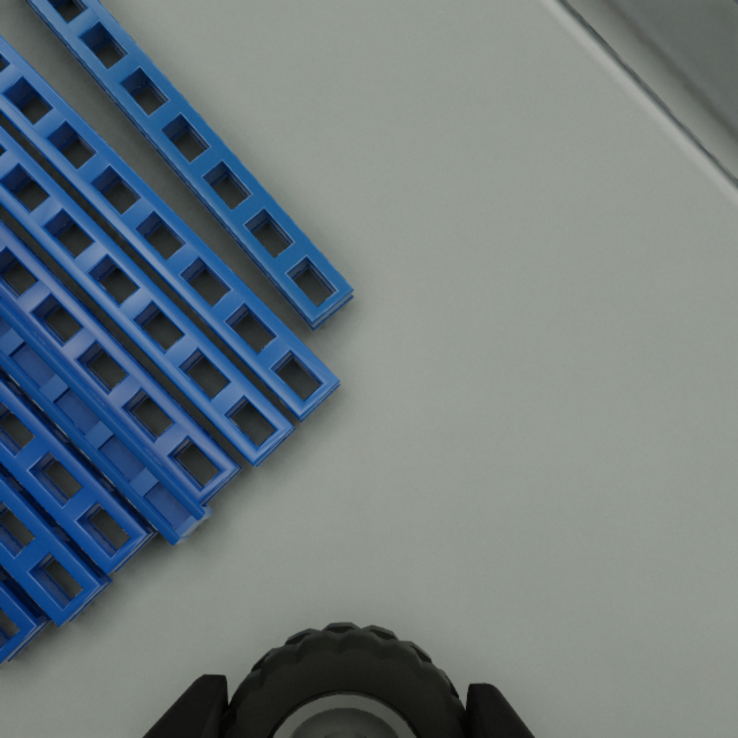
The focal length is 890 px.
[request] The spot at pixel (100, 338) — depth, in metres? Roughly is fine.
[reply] Close to 0.15 m.
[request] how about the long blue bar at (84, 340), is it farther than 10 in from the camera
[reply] No.
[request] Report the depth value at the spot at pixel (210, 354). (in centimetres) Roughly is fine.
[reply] 15 cm or so.
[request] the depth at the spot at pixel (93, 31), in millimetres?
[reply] 162 mm.
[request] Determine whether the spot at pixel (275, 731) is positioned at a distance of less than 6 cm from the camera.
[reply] No.
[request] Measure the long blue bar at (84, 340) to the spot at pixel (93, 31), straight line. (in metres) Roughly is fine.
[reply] Somewhere around 0.06 m.
